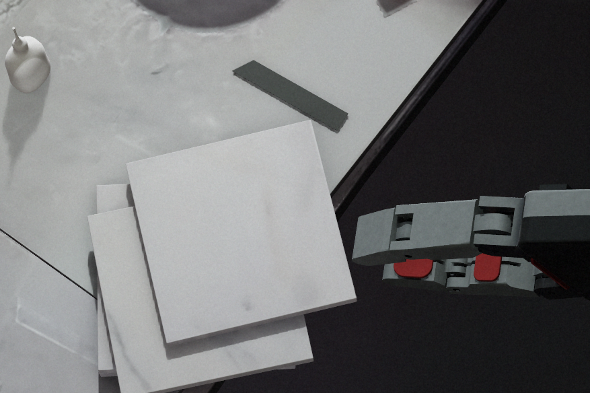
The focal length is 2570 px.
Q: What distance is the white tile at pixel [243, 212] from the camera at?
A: about 2.0m
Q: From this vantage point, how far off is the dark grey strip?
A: about 2.1m
